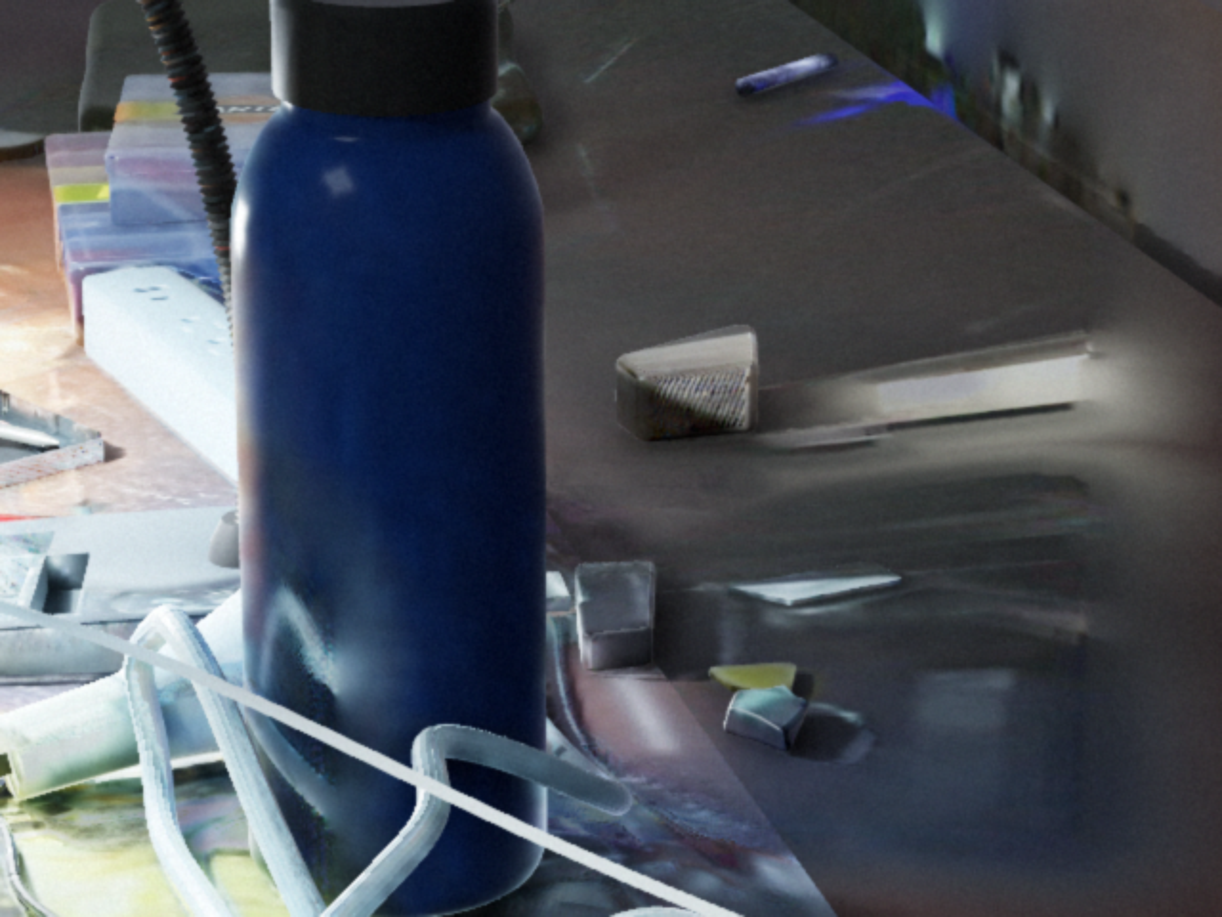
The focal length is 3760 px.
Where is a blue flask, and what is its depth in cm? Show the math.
Position in the image: (346, 621)
Edges: (236, 434), (545, 434)
Apparent size = 545 − 236 = 309 px
True size ≈ 8.3 cm
Distance = focal length × true size / apparent size = 3760 × 8.3 / 309 = 101.0 cm
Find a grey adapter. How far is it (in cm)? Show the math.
Position in the image: (613, 589)
Edges: (576, 616), (652, 616)
Apparent size = 652 − 576 = 76 px
True size ≈ 2.5 cm
Distance = focal length × true size / apparent size = 3760 × 2.5 / 76 = 123.7 cm
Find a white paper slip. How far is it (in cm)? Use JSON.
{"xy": [783, 593], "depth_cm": 127.5}
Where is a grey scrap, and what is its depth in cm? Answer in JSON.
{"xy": [762, 717], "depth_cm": 115.9}
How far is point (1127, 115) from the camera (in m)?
1.751
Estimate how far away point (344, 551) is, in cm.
100.1
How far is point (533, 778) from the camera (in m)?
1.031
